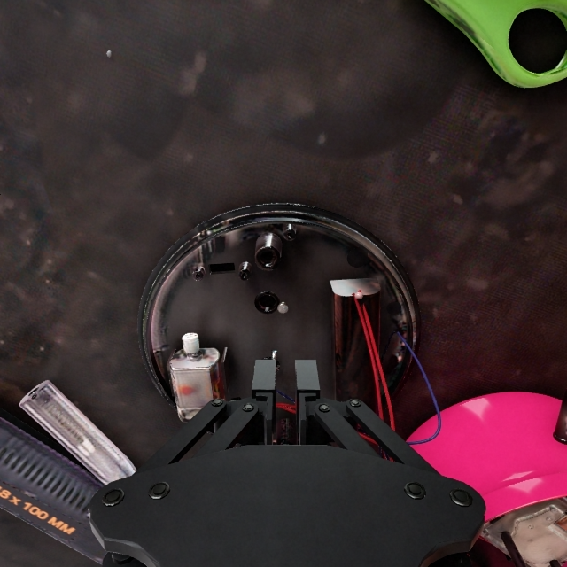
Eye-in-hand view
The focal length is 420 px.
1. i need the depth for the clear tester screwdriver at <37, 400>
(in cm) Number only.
17.7
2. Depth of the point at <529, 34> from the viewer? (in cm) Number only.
13.4
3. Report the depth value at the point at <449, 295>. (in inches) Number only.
6.7
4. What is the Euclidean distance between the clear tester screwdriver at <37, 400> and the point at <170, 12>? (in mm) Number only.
158
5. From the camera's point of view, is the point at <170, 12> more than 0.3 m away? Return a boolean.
false
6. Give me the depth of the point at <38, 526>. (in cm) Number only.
19.1
